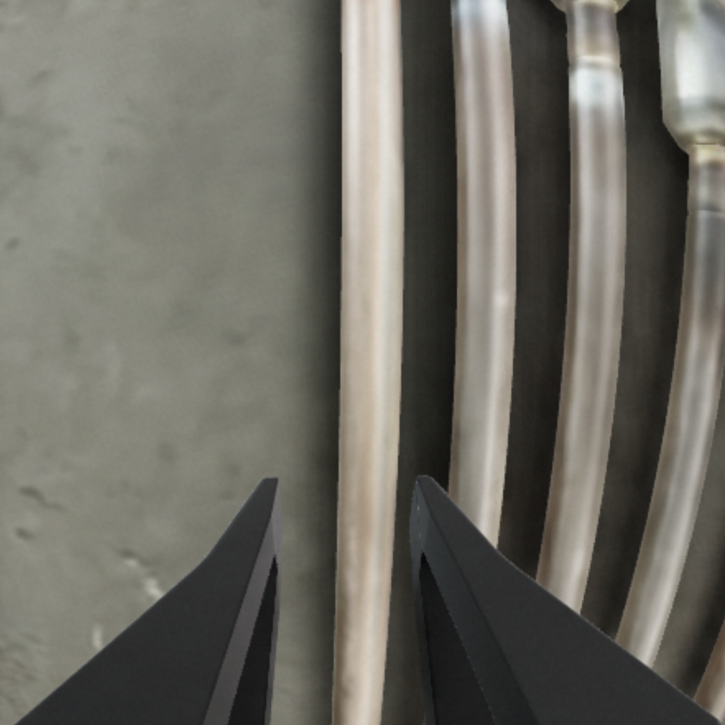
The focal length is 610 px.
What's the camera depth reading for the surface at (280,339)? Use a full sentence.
The distance from the camera to the surface at (280,339) is 14.4 centimeters.

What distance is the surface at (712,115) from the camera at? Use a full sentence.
In this image, the depth of the surface at (712,115) is roughly 12.1 centimeters.

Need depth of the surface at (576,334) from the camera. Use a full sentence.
Along the camera's viewing axis, the surface at (576,334) is 13.0 centimeters out.

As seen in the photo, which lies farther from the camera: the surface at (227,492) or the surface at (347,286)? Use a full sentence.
Between the surface at (227,492) and the surface at (347,286), the greater distance from the camera belongs to the surface at (227,492).

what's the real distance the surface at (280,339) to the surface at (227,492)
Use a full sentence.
The Euclidean distance from the surface at (280,339) to the surface at (227,492) measures 4.1 centimeters.

